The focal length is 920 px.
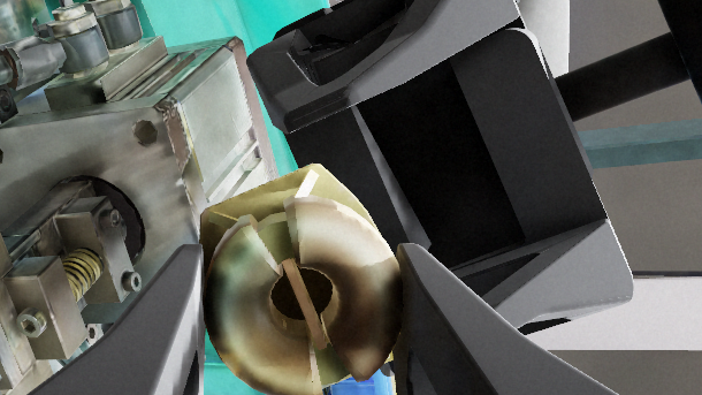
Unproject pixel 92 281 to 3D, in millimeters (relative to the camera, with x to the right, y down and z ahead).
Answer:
(-94, 31, 332)

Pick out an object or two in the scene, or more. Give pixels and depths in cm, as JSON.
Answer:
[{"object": "coil", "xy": [292, 314], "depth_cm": 13.5}]

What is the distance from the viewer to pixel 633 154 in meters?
0.89

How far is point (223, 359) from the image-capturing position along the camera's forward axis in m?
0.12

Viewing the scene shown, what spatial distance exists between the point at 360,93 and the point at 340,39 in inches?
2.78

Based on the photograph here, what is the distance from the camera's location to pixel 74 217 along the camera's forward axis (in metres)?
0.33

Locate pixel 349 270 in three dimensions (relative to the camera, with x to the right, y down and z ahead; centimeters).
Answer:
(0.0, 0.9, 11.9)

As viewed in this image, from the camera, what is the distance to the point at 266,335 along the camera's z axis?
0.12m

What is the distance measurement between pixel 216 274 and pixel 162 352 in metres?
0.03

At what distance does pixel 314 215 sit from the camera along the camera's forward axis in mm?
118

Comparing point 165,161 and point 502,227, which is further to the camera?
point 165,161

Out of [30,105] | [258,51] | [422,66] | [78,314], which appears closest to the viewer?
[422,66]

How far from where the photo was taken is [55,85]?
0.36 metres

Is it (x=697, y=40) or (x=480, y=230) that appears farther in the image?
(x=480, y=230)

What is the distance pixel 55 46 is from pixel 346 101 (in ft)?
0.75

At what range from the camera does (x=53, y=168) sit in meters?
0.36

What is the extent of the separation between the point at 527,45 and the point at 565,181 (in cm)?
3.5

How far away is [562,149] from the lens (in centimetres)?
23.2
